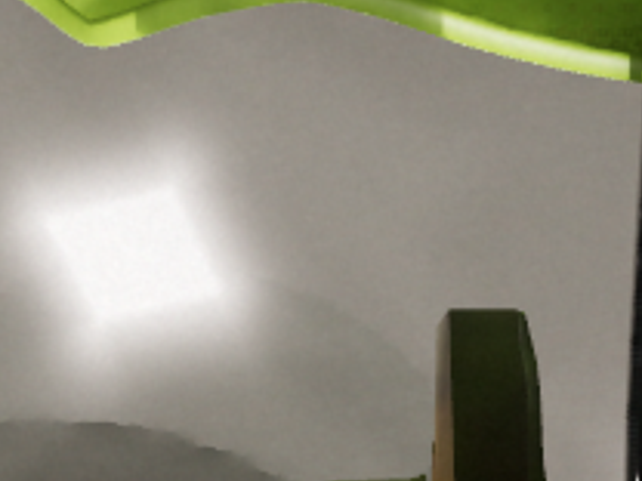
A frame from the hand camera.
How far are the point at column 501, row 337 and the point at column 356, row 4 from each other? I need it in cm.
3.7
Kindly provide the distance between the point at column 513, row 374 and the point at column 501, row 460. I need it in cm.
1.4
What's the camera's distance to the point at column 501, row 337? I need it in cm.
15.5
Could you check if the point at column 356, row 4 is closer to the camera than 7 cm? Write 1 for yes and 0 for no.
0
Quick one: depth of the point at column 501, row 460? I need it in cm.
13.6
i need the depth for the point at column 152, row 4
I need it in cm.
18.2
I'd like the distance from the camera to the point at column 513, row 374. I need it in cm.
14.9
